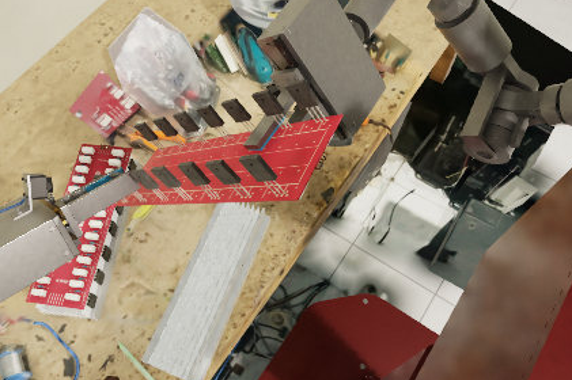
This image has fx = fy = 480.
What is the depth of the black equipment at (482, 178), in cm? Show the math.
Real size: about 8.4 cm
Edges: (474, 170), (493, 189)
Apparent size = sqrt((493 - 474)^2 + (189 - 170)^2) = 27 px
Depth = focal length * real size / apparent size = 480 * 8.4 / 27 = 149.3 cm
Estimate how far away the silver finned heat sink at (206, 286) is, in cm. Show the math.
Real size: about 10.1 cm
Edges: (182, 275), (237, 300)
Apparent size = sqrt((237 - 182)^2 + (300 - 275)^2) = 60 px
Depth = focal length * real size / apparent size = 480 * 10.1 / 60 = 80.8 cm
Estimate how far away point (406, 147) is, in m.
1.706
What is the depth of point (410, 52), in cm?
102.8
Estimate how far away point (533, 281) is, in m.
0.282
